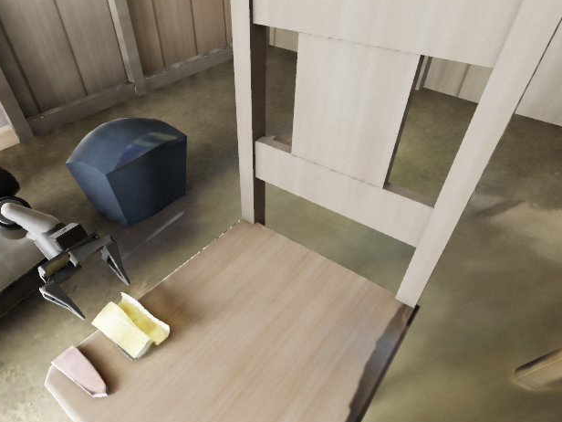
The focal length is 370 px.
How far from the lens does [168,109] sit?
7.042 ft

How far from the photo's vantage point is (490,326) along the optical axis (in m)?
1.132

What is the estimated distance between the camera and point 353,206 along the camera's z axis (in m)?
0.590

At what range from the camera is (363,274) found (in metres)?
1.258

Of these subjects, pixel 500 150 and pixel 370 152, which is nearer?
pixel 370 152

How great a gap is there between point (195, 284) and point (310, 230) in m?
0.823

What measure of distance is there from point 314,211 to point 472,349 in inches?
27.77

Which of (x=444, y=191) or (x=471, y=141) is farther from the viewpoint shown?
(x=444, y=191)

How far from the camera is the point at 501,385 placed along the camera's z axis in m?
0.995

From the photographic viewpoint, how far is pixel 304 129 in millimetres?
568

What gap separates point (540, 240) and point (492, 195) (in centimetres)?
26.4

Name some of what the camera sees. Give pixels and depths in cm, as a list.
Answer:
- wooden chair [317, 364]: 53.2 cm
- small pink sanding block [78, 368]: 49.2 cm
- dark blue container [121, 180]: 123.7 cm

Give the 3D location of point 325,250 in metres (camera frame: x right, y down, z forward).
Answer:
(0.152, 0.148, 1.333)

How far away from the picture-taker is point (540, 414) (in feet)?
3.099

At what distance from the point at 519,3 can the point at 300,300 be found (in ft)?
1.493

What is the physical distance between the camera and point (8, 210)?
0.508 meters

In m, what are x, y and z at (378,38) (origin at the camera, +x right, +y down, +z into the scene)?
(0.105, -0.191, 0.442)

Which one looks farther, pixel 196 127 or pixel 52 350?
pixel 196 127
